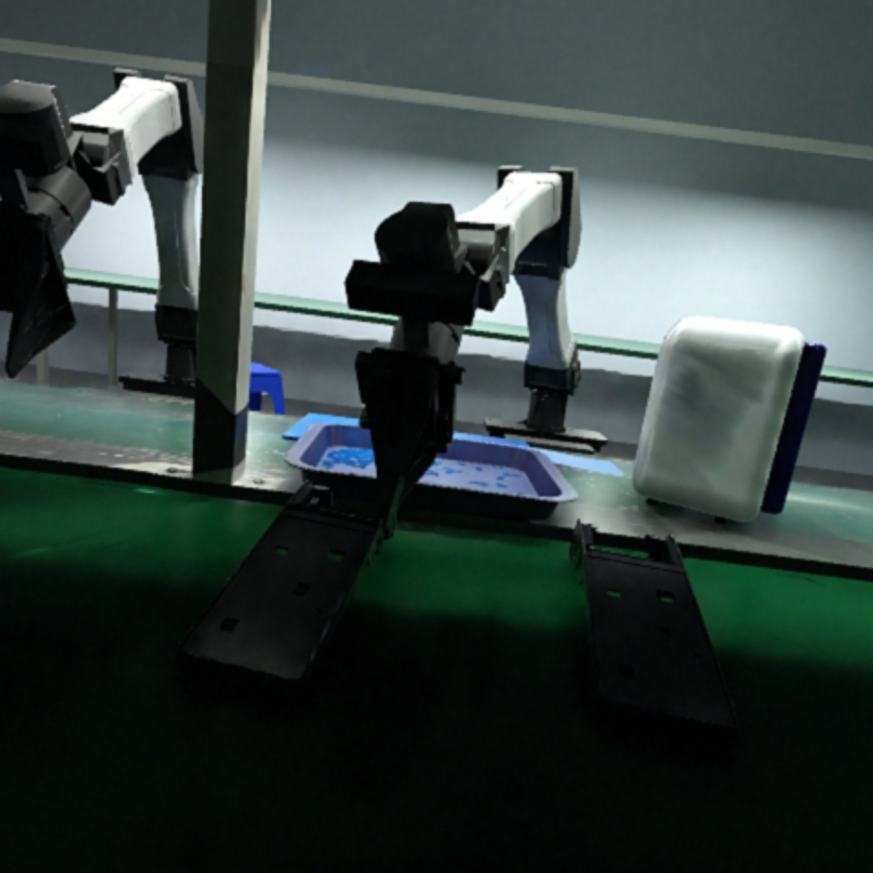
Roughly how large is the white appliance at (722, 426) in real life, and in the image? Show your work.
Actual size ~ 19.9 cm
Endpoints: (700, 510), (750, 322)
Size in pixels = sqrt((750 - 700)**2 + (510 - 322)**2) = 195 px
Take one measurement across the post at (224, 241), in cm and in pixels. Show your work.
Actual size ~ 5.1 cm
Endpoints: (200, 241), (258, 243)
Size in pixels = sqrt((258 - 200)**2 + (243 - 241)**2) = 58 px
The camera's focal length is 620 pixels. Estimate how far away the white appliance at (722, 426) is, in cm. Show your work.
Depth = focal length * actual size / size in pixels = 620 * 19.9 / 195 = 63.3 cm
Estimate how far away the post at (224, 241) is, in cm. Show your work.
Depth = focal length * actual size / size in pixels = 620 * 5.1 / 58 = 54.5 cm
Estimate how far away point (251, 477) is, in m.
0.62
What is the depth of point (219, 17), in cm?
49.8
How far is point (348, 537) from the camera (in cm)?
45.3
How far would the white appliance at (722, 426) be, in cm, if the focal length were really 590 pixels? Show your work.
Depth = focal length * actual size / size in pixels = 590 * 19.9 / 195 = 60.2 cm
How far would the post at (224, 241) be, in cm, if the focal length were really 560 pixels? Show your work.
Depth = focal length * actual size / size in pixels = 560 * 5.1 / 58 = 49.2 cm
